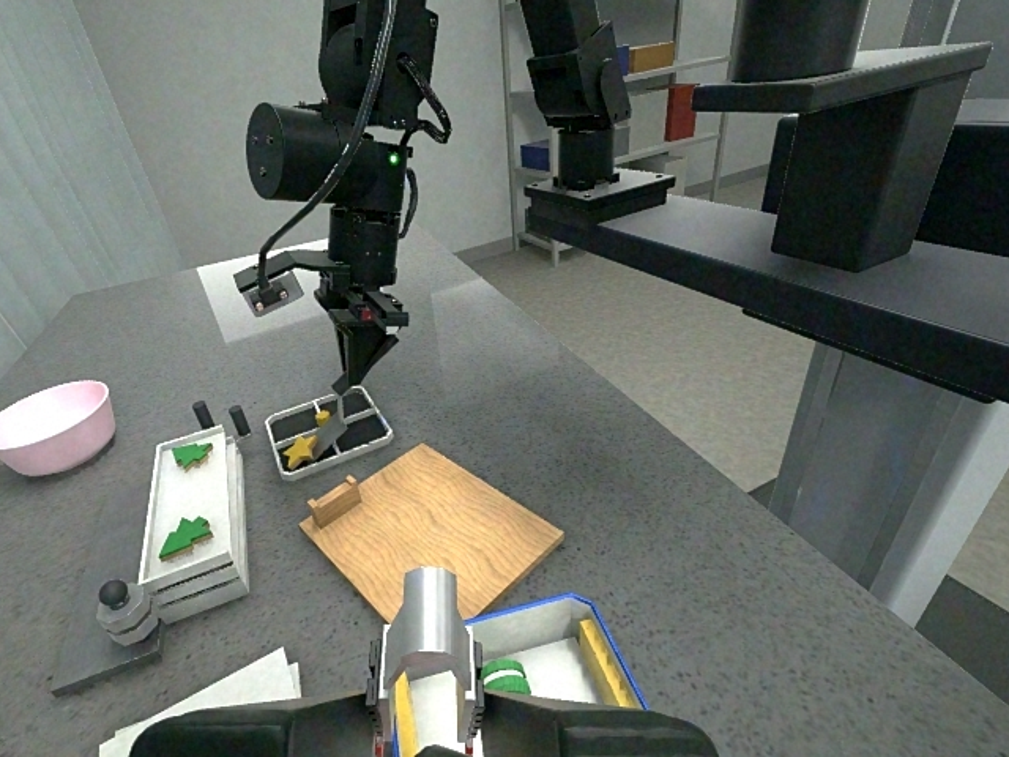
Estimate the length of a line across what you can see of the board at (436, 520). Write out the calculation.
Real span ~ 13.1 cm
Endpoints: (357, 593), (480, 481)
Apparent span = sqrt((480 - 357)**2 + (593 - 481)**2) = 166 px
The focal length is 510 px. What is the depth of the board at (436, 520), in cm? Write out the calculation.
Distance from the camera = focal length * real span / apparent span = 510 * 13.1 / 166 = 40.2 cm
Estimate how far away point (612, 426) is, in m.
0.47
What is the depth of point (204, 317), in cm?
85.3
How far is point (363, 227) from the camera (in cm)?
39.5
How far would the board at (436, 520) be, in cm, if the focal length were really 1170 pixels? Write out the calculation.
Distance from the camera = focal length * real span / apparent span = 1170 * 13.1 / 166 = 92.3 cm
